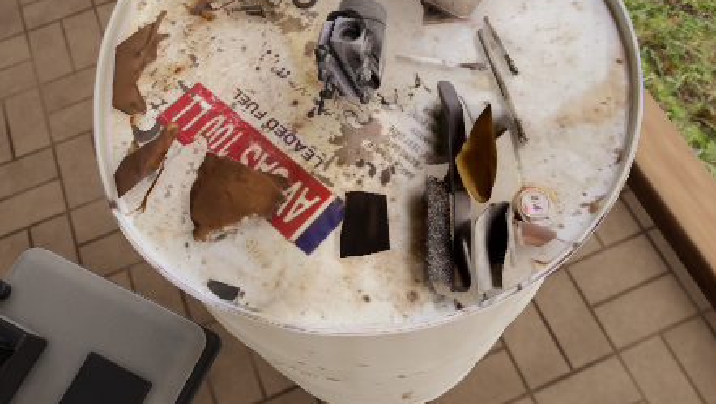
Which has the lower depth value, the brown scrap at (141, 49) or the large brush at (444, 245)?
The nearer one is the large brush.
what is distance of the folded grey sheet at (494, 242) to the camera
55.1 centimetres from the camera.
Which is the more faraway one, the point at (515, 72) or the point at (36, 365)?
It would be the point at (36, 365).
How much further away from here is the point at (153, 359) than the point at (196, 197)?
Around 61.1 centimetres deeper.
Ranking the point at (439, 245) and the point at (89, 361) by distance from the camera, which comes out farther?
The point at (89, 361), by depth.
